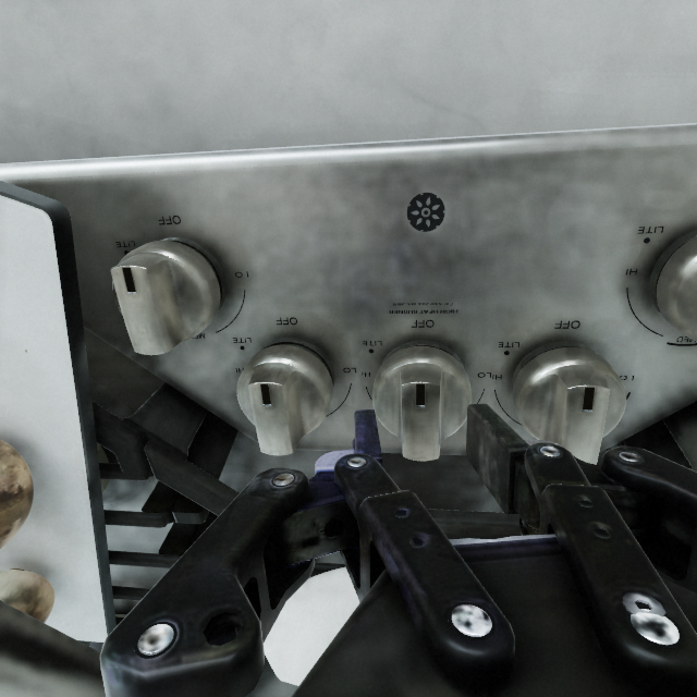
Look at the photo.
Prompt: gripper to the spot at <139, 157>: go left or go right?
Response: left

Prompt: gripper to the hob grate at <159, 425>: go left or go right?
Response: left

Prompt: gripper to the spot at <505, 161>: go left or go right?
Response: right

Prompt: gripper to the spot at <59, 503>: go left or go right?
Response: left

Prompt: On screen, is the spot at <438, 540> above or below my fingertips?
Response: below

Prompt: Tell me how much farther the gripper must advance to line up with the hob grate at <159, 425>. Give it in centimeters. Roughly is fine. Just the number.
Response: 6

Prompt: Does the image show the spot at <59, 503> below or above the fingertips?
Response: below

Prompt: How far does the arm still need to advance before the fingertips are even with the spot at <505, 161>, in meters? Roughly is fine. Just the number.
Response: 0.03

